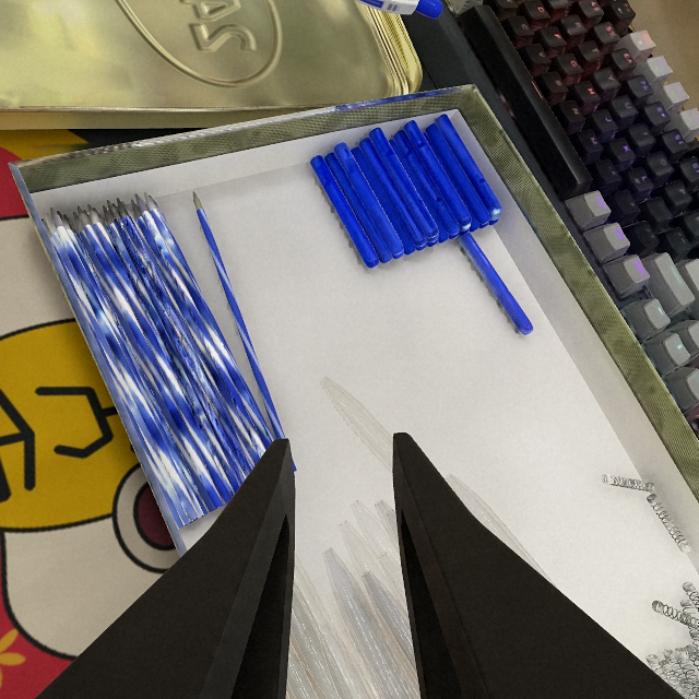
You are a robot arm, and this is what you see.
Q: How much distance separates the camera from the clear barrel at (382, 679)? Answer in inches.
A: about 6.0in
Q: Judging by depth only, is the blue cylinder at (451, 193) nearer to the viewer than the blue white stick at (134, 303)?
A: no
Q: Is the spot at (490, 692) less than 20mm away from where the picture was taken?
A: no
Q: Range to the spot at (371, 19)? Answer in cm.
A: about 28.5cm
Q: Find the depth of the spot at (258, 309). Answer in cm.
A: about 20.5cm
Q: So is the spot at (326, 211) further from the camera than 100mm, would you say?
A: yes
